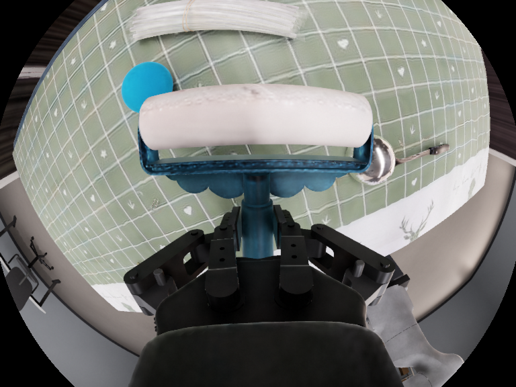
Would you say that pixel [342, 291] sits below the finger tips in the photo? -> yes
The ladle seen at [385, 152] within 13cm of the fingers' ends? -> no
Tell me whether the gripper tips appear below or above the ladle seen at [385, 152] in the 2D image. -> below
